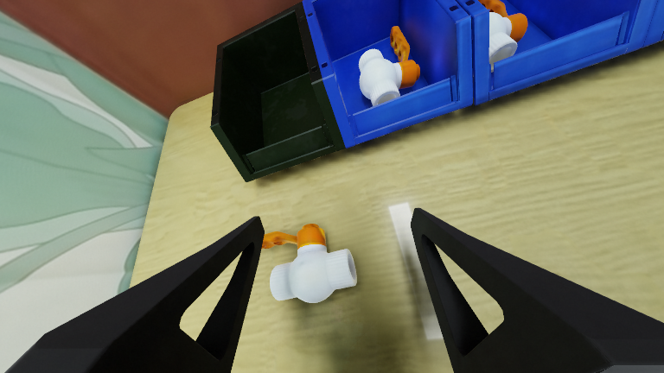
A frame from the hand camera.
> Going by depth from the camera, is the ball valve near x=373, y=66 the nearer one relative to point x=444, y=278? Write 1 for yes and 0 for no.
0
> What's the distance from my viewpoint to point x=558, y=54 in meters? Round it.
0.16 m
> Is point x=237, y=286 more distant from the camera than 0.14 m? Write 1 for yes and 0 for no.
0
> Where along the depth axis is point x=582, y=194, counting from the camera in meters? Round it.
0.15 m
